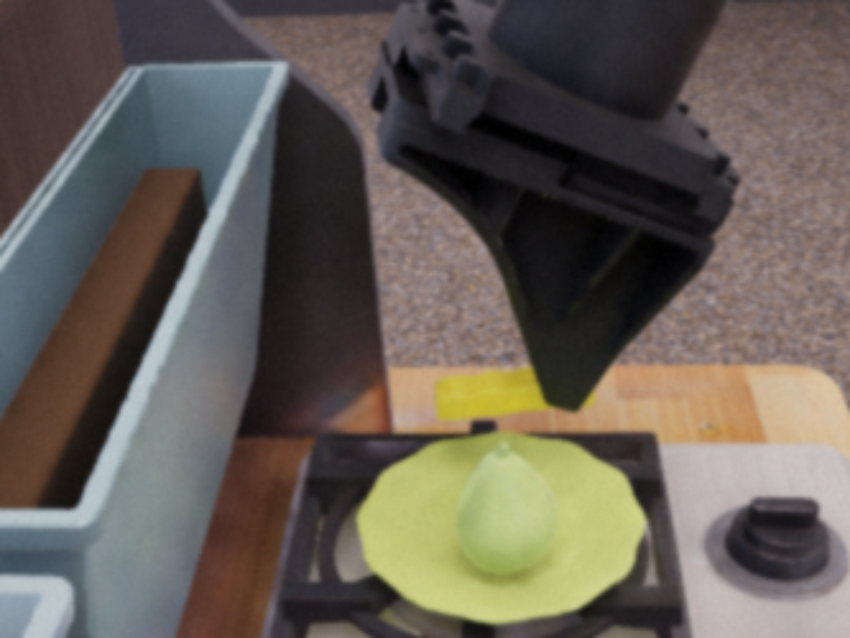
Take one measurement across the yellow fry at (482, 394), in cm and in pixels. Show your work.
Real size ~ 3.5 cm
Edges: (434, 400), (539, 387)
Size in the image = sqrt((539 - 434)**2 + (400 - 387)**2) = 106 px
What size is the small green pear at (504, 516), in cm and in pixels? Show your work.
Real size ~ 3.4 cm
Edges: (467, 479), (543, 556)
Size in the image = sqrt((543 - 467)**2 + (556 - 479)**2) = 108 px
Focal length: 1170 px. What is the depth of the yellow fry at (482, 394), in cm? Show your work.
Depth = focal length * real size / size in the image = 1170 * 3.5 / 106 = 38.6 cm
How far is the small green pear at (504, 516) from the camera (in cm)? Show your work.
Depth = focal length * real size / size in the image = 1170 * 3.4 / 108 = 36.8 cm
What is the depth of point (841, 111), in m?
2.150
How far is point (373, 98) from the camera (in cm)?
34.3
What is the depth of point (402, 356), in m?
1.547
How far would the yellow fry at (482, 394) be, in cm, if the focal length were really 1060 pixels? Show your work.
Depth = focal length * real size / size in the image = 1060 * 3.5 / 106 = 35.0 cm
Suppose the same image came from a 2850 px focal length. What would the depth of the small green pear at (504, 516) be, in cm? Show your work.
Depth = focal length * real size / size in the image = 2850 * 3.4 / 108 = 89.7 cm
